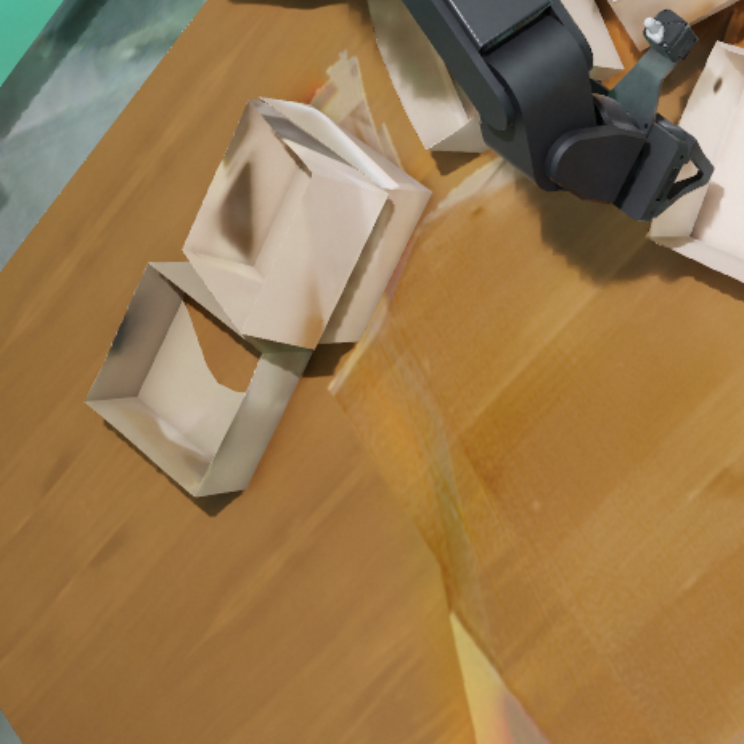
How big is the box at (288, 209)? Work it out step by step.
Physical span ≈ 16.7 cm
Edge pixels: (234, 324), (321, 141)
Span in the image = √((321 - 234)² + (324 - 141)²) = 203 px
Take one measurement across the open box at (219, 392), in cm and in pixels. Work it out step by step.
Physical span ≈ 16.9 cm
Edge pixels: (112, 340), (279, 422)
Span in the image = √((279 - 112)² + (422 - 340)²) = 186 px
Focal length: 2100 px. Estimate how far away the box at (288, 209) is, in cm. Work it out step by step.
Distance = focal length × physical span / span in the image = 2100 × 16.7 / 203 = 172.8 cm
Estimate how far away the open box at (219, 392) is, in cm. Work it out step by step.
Distance = focal length × physical span / span in the image = 2100 × 16.9 / 186 = 190.8 cm
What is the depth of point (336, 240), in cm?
170.5
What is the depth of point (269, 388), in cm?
182.9
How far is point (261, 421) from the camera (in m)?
1.85
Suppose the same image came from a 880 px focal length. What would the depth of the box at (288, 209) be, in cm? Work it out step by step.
Distance = focal length × physical span / span in the image = 880 × 16.7 / 203 = 72.4 cm
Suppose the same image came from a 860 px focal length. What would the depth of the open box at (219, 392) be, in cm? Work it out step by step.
Distance = focal length × physical span / span in the image = 860 × 16.9 / 186 = 78.1 cm
